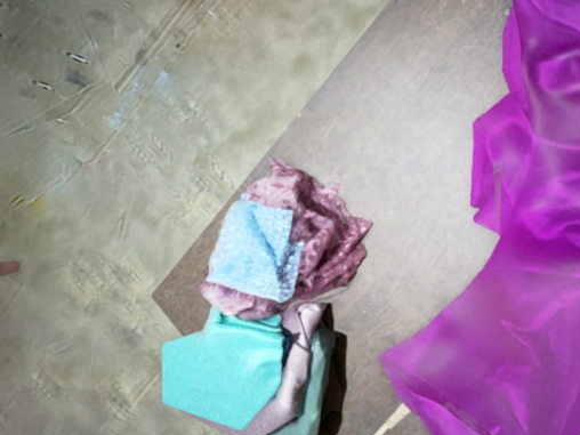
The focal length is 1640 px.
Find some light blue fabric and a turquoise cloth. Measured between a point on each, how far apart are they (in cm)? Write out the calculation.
Light blue fabric: pixel (268, 256), depth ≈ 333.2 cm
Turquoise cloth: pixel (215, 386), depth ≈ 337.6 cm
Offset in the image plane ≈ 29.2 cm
Depth offset = 337.6 − 333.2 = 4.4 cm
Distance = √(offset in the image plane² + depth offset²) = √(29.2² + 4.4²) = 29.5 cm
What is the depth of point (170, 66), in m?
4.458
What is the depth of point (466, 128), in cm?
332.5
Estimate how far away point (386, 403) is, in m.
3.413
